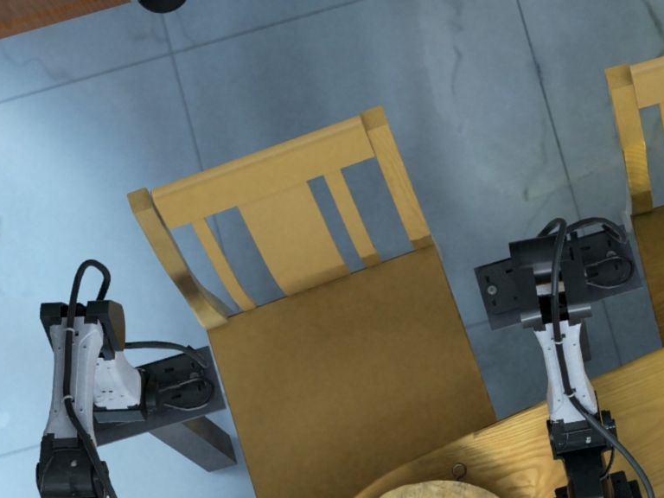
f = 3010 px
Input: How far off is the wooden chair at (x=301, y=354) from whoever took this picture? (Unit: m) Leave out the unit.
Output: 4.66
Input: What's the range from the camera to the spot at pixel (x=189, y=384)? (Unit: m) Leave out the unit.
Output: 4.30
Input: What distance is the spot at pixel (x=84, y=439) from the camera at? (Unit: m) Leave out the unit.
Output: 3.76
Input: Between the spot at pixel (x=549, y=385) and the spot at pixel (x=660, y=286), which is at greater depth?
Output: spot at pixel (x=660, y=286)
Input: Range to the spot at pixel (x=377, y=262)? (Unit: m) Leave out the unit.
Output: 4.65
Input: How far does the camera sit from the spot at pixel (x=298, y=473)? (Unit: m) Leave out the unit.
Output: 4.62
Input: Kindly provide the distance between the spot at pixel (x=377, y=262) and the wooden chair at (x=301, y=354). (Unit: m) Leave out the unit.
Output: 0.19
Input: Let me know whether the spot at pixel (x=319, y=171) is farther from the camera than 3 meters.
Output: yep
